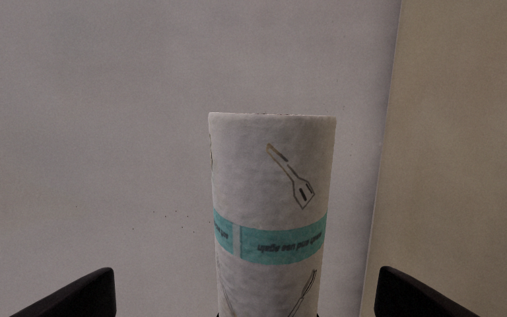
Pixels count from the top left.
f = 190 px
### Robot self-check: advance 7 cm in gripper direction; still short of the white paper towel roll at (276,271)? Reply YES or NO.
NO

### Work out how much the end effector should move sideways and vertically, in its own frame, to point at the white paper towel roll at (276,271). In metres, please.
Right: 0.016 m, down: 0.018 m

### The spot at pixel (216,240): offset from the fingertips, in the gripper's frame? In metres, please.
Left: 0.021 m, down: 0.012 m, forward: 0.056 m

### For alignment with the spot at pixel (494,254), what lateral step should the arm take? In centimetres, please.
Right: 27.2 cm

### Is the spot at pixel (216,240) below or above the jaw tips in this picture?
Above

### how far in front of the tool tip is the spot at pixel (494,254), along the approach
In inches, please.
5.2 in

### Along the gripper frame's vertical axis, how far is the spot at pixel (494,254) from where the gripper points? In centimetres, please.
Down: 7.3 cm

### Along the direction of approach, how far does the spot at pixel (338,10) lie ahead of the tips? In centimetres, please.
30.0 cm

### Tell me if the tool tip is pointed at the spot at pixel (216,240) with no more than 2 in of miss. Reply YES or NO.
YES

